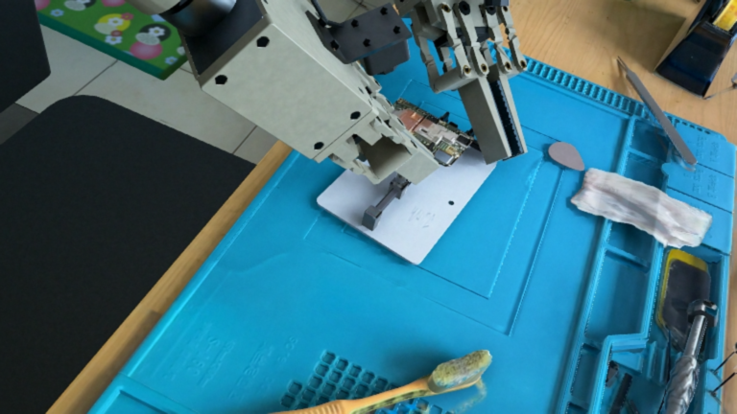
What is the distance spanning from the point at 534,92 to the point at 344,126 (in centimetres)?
29.5

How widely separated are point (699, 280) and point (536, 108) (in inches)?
7.21

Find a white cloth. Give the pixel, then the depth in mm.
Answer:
[648, 211], 464 mm

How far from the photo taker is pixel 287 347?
366 mm

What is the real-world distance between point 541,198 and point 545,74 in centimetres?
14.8

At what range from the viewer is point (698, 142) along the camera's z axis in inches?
20.84

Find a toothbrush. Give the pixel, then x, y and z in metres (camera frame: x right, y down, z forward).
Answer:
[466,372], at (0.053, 0.089, 0.356)

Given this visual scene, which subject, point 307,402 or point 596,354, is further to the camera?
point 596,354

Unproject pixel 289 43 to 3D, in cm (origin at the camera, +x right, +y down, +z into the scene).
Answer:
(-3.1, -6.5, 26.2)

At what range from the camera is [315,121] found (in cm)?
30.1

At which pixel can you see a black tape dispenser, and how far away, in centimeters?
(704, 52), 58.0 centimeters

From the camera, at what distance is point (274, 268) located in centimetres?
39.8

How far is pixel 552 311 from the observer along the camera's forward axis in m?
0.413

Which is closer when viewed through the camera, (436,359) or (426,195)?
(436,359)

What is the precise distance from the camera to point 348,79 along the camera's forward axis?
305mm

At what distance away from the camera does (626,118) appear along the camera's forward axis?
0.554 m

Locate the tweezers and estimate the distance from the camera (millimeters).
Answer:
(655, 113), 545 millimeters

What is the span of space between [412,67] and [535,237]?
0.186 metres

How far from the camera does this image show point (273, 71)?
0.886ft

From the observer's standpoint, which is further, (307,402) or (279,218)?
(279,218)

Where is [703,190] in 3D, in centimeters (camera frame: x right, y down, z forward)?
(24.9, -1.2, 49.2)
